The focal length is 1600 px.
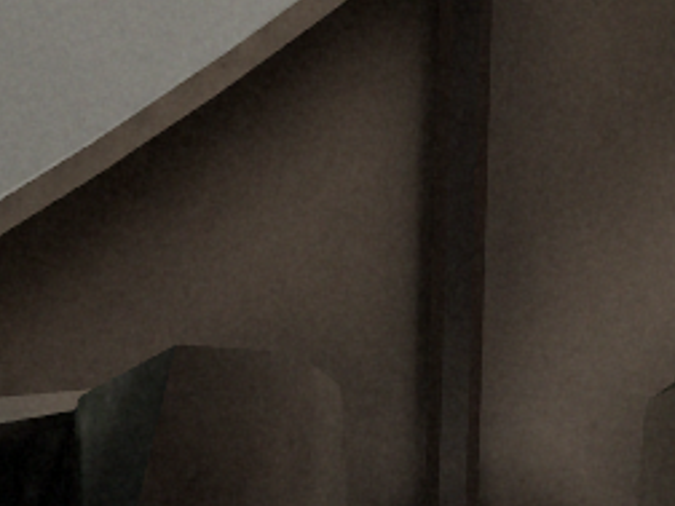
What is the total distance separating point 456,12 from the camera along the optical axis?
10.4 cm

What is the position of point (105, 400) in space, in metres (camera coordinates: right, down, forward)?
(-0.006, 0.004, 0.041)

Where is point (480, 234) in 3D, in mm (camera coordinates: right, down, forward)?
(9, -1, 104)

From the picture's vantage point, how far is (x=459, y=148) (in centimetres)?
10.3

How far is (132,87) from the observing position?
0.071 metres

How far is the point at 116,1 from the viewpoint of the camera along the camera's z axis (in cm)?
7.1

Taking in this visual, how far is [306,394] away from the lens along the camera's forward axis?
7.0 cm

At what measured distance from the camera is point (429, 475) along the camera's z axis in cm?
10.3

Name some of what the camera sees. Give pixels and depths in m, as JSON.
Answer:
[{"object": "thin bent rod", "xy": [445, 365], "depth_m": 0.102}]

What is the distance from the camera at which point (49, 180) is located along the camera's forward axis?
7.2 centimetres

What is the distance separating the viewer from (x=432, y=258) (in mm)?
104
